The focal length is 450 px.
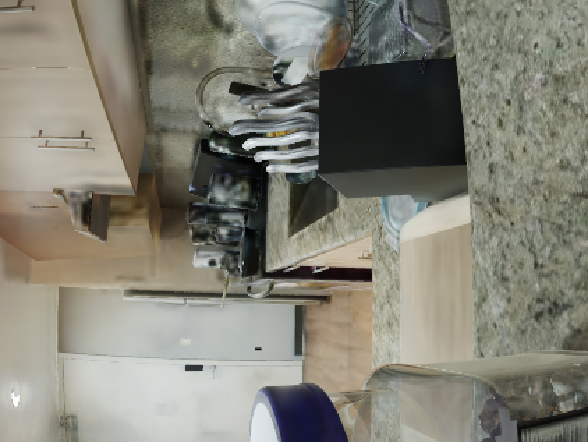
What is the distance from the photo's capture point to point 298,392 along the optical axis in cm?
16.9

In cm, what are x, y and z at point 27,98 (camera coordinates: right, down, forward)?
(-63.1, -29.6, 90.4)

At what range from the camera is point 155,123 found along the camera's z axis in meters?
1.839

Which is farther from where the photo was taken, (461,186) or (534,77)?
(461,186)

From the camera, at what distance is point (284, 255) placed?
1.577 m

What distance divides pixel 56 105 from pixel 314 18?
633 mm

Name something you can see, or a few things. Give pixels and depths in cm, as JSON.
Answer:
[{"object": "knife", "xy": [251, 95], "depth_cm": 57.1}]

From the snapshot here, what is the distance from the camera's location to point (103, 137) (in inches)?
46.27

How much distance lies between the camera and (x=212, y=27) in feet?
3.842

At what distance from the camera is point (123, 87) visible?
120.8cm

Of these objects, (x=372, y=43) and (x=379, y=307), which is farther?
(x=379, y=307)

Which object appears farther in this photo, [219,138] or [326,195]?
[219,138]

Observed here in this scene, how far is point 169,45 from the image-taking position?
4.114 ft

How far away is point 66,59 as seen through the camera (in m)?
0.766

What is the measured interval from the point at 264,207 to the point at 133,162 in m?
0.635

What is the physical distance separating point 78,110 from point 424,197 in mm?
859

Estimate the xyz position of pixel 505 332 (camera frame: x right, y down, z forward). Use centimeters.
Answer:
(16.4, 8.6, 31.2)

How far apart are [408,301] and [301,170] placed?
0.249 m
